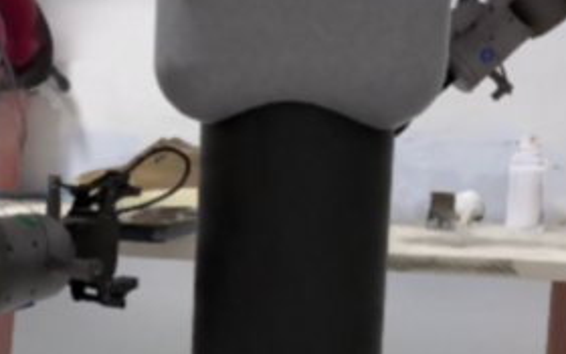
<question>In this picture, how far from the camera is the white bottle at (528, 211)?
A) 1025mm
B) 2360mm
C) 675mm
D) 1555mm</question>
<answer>A</answer>
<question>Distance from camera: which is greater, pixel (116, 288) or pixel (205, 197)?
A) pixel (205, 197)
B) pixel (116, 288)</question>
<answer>B</answer>
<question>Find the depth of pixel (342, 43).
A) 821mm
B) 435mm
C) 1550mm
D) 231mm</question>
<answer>B</answer>
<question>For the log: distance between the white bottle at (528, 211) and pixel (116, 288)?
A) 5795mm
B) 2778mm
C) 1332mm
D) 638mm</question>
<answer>D</answer>
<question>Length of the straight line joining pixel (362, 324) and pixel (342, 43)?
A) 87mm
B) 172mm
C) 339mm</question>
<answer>B</answer>
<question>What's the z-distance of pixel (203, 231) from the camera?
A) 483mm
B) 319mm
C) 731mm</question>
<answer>A</answer>
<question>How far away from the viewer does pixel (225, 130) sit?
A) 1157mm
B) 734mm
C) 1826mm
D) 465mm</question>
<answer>D</answer>
